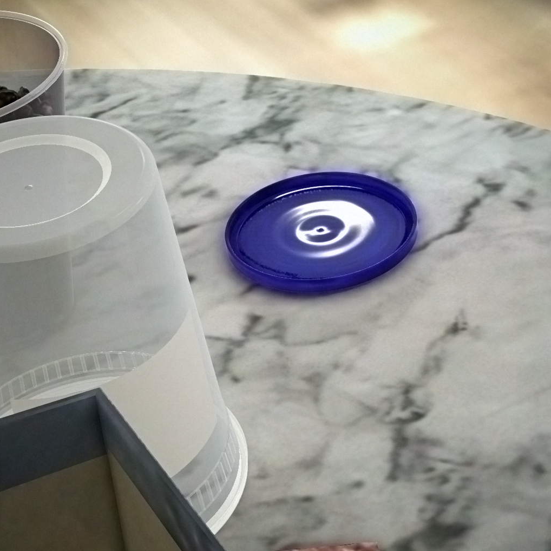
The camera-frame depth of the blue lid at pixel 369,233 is 72.9 cm.
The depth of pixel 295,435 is 63.0 cm.
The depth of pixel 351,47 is 245.0 cm.
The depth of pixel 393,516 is 58.9 cm.
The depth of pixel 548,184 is 75.3 cm.
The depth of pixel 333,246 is 72.4 cm.
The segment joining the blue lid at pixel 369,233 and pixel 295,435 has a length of 13.2 cm.
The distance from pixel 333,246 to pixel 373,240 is 1.8 cm.
